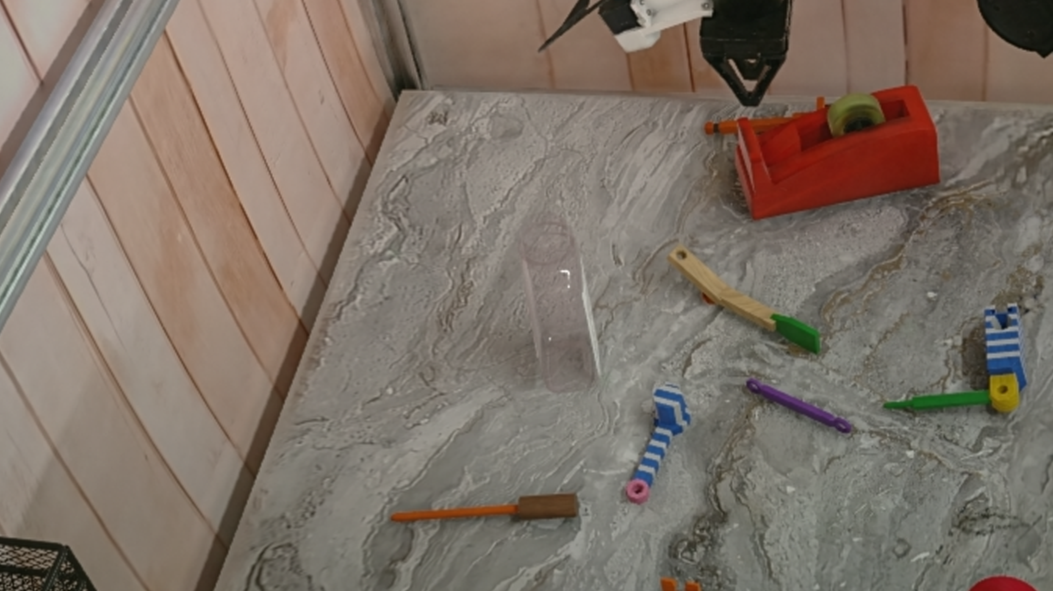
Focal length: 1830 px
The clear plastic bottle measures 0.04m across.
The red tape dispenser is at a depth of 1.41m.
